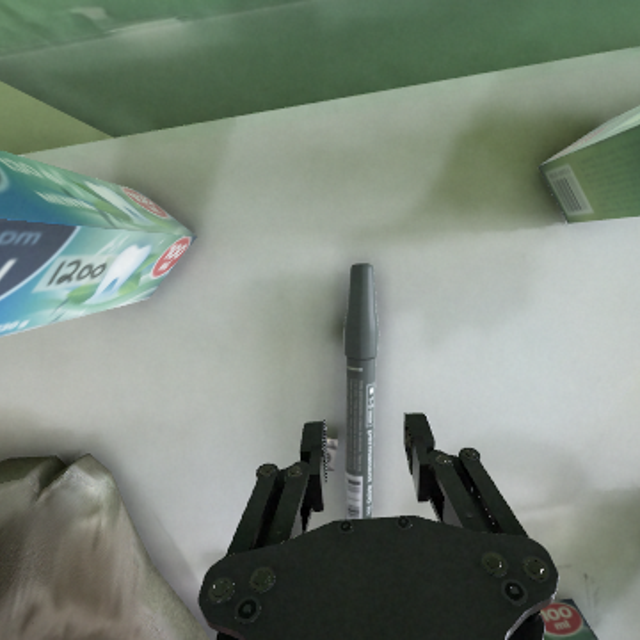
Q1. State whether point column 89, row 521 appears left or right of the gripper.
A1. left

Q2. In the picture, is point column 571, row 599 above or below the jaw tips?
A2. below

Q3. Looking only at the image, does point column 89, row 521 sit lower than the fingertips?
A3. yes

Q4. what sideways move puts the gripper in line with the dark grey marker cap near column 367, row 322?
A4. right by 0.1 inches

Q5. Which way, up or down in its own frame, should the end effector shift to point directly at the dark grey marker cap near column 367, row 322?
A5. up

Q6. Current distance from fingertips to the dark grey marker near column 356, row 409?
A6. 1.1 inches

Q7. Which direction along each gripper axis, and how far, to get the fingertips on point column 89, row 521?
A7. left by 5.2 inches, down by 2.2 inches, forward by 0.3 inches

